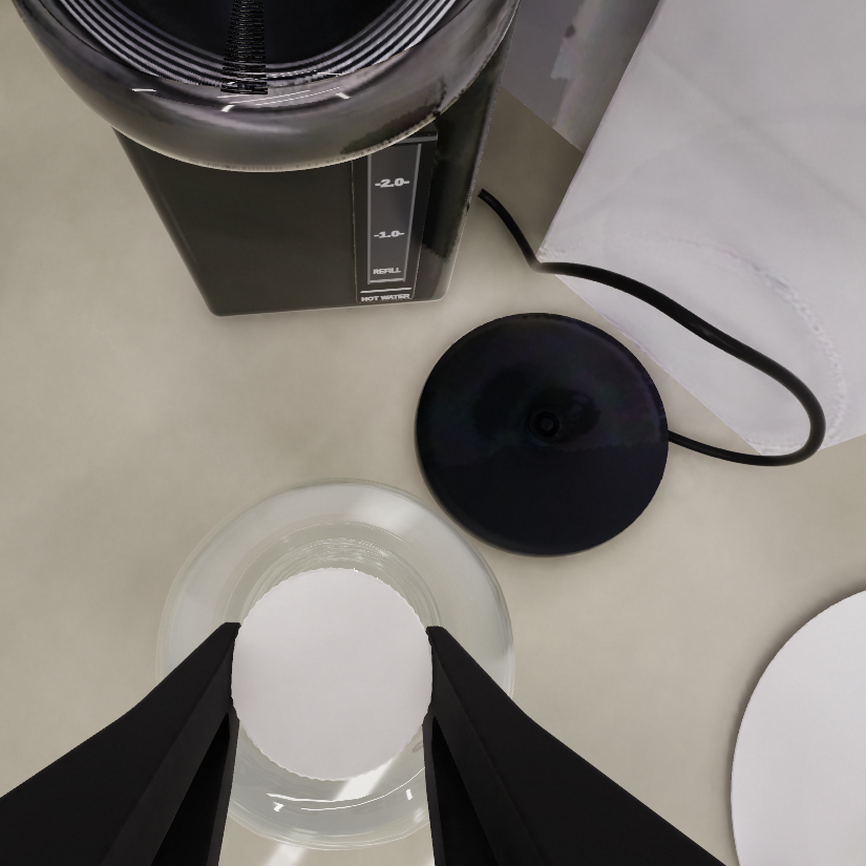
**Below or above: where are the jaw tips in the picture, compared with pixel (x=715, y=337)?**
below

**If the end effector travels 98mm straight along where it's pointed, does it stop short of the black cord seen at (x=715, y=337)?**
yes

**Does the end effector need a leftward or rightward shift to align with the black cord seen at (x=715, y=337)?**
right

